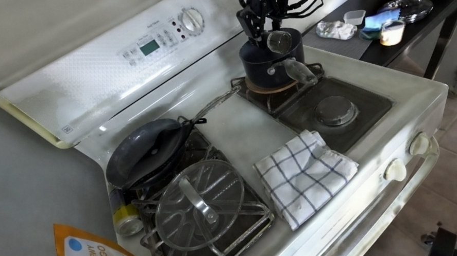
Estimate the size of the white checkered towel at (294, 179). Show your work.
Physical span ≈ 15.5 cm
Endpoints: (270, 200), (330, 149)
Span in pixels = √((330 - 270)² + (200 - 149)²) = 79 px
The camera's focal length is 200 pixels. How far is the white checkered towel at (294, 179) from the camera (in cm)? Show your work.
Depth = focal length × physical span / span in pixels = 200 × 15.5 / 79 = 39.2 cm
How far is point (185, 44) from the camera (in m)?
0.570
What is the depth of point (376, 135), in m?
0.424
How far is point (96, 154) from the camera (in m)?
0.601
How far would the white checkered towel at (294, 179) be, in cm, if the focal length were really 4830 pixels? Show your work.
Depth = focal length × physical span / span in pixels = 4830 × 15.5 / 79 = 947.7 cm
